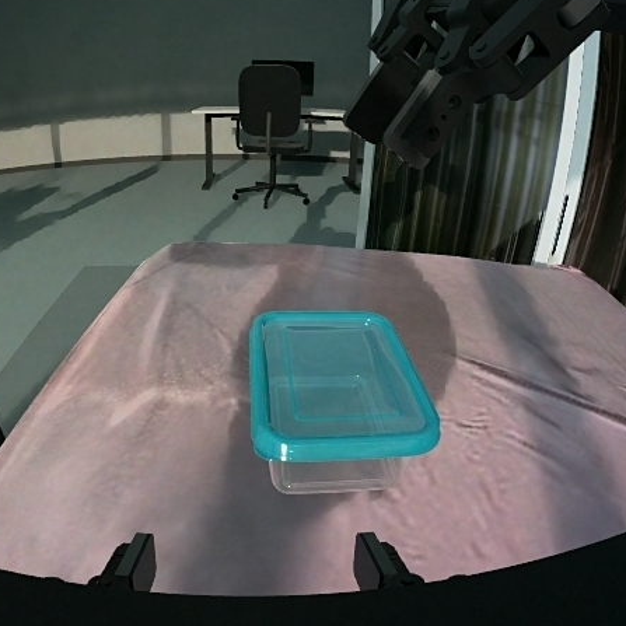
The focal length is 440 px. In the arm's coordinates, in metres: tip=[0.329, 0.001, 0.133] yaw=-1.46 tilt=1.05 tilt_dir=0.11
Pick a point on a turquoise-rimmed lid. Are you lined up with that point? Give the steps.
Turquoise-rimmed lid: at (384, 405)
Spot straight below the gripper: (253, 594)
Error right in the picture ≈ 0.076 m
Error up in the picture ≈ 0.086 m
Picture right, in the arm's axes = (cos(yaw), sin(yaw)) = (cos(-1.46), sin(-1.46)) = (0.111, -0.994)
Picture up, in the arm's axes = (-sin(yaw), cos(yaw)) = (0.994, 0.111)
Move = error right · picture right + error up · picture up = 0.076 · (0.111, -0.994) + 0.086 · (0.994, 0.111) = (0.094, -0.066) m
Goal = tip + move = (0.329, 0.001) + (0.094, -0.066) = (0.423, -0.065) m
Distance to move = √(0.094² + (-0.066)²) = 0.115 m
Lined up (within 0.02 m)? 0.115 ≥ 0.02, so no
